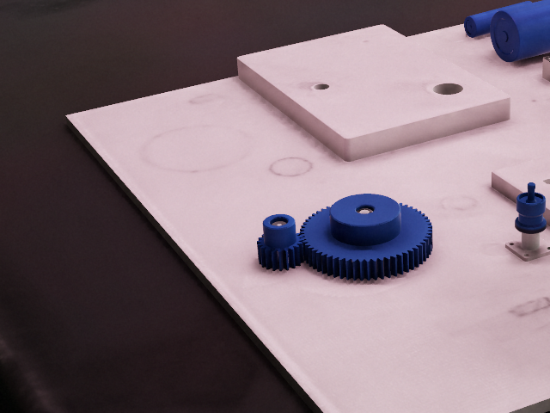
(1) Of the small blue stepped cylinder at (529, 207) and pixel (494, 395), which is a longer way from the camera?
Solution: small blue stepped cylinder at (529, 207)
(2) Give the 3D distance separating the small blue gear at (273, 251) and the large blue round gear at (365, 235). In inches, please.
Solution: 1.7
(3) Camera-to-small blue gear at (273, 251) range? In inches, please.
Solution: 23.9
(4) What depth would a depth sensor at the camera report for the large blue round gear at (365, 235)? In inches, please.
Solution: 23.8
(5) For this image, determine the depth of pixel (9, 409). In inches, please.
Solution: 21.7
(6) Tell me the distance between the camera and pixel (451, 233). In inches, please.
Solution: 24.9
(7) I'd like the distance from the camera to pixel (221, 72). In inches, please.
Solution: 33.9
